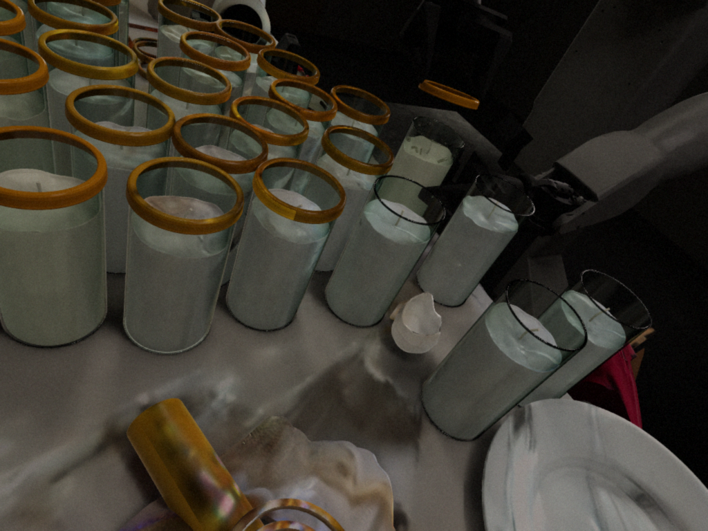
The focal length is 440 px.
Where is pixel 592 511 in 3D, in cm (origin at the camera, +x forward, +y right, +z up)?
(38.7, 21.1, -21.8)

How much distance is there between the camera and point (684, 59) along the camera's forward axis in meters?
0.781

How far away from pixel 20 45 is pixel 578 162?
2.124 ft

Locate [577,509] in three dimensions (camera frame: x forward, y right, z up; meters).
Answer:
(0.383, 0.196, -0.214)

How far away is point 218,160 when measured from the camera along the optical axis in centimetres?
32.1

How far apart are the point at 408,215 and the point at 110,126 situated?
10.62 inches

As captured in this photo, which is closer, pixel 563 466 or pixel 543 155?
pixel 563 466

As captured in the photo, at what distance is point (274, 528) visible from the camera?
0.830ft

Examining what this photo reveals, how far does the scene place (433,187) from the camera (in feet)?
1.760

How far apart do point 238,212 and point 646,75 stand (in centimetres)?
83.1

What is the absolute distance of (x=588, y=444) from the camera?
1.370 ft

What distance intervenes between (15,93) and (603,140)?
684mm

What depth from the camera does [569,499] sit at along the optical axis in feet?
1.271

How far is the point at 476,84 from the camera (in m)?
0.548

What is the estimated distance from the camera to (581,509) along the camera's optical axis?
1.261ft

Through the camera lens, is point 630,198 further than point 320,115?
Yes

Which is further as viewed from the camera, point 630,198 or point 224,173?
point 630,198
